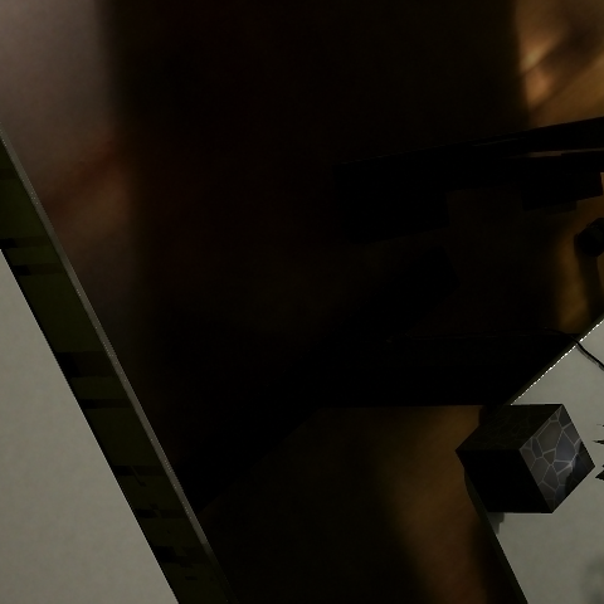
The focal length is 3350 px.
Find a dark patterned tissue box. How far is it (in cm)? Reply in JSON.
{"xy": [529, 464], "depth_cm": 445.5}
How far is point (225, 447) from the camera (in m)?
5.167
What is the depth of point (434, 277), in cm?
549.2
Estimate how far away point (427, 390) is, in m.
5.096
